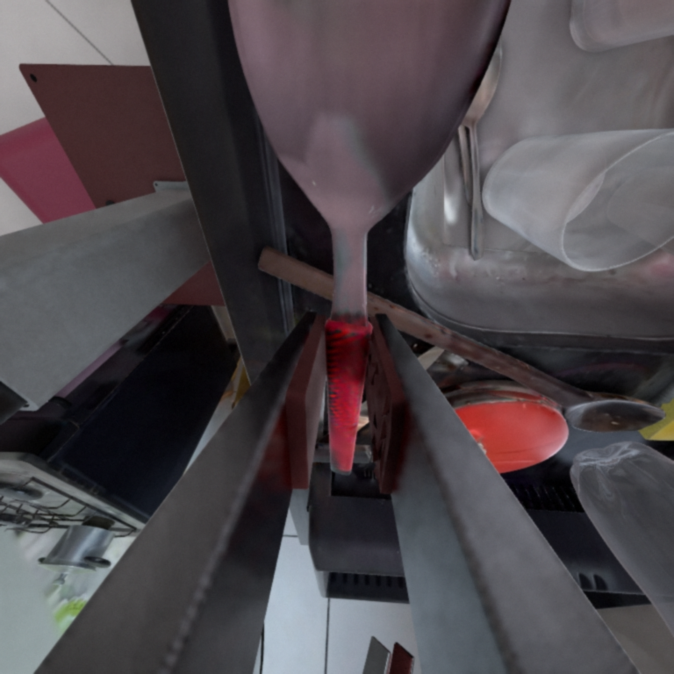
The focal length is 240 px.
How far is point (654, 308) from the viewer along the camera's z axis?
23.9 cm

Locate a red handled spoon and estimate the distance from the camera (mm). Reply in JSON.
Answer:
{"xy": [371, 77], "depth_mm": 41}

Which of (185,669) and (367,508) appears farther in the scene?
(367,508)

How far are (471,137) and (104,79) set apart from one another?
2.544ft

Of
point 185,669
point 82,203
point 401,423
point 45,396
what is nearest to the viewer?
point 185,669

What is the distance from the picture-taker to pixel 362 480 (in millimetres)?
353

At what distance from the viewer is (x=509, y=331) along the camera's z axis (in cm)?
21.9

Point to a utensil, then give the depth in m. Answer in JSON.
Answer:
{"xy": [465, 166], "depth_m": 0.219}

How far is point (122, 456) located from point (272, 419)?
91.3 cm

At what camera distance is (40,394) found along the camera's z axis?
28.0cm

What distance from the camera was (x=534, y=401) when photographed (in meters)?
0.218

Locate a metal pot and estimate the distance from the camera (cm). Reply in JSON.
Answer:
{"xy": [84, 543], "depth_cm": 64.2}

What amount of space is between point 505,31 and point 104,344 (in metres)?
0.541

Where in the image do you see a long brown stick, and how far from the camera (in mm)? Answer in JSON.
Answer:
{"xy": [572, 398], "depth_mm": 212}

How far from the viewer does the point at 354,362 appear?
0.228 ft

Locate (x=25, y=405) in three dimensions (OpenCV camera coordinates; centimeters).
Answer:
(-36.4, 8.0, 28.4)

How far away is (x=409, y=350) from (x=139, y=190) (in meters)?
0.891

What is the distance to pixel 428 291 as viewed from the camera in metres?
0.229

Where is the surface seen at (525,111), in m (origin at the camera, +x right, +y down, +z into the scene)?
(0.154, -0.184, 0.198)

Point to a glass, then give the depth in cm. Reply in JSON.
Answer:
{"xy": [586, 201], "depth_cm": 18.9}

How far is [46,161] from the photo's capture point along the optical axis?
86.9cm

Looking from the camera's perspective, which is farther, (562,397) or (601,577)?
(601,577)
